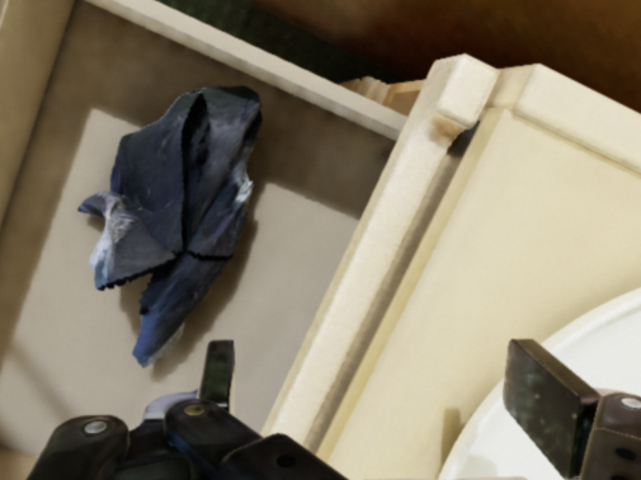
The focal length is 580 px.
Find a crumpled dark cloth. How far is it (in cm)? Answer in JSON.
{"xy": [160, 205], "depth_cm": 34.0}
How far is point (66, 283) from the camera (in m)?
0.400
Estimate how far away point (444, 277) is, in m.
0.234
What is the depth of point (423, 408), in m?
0.248
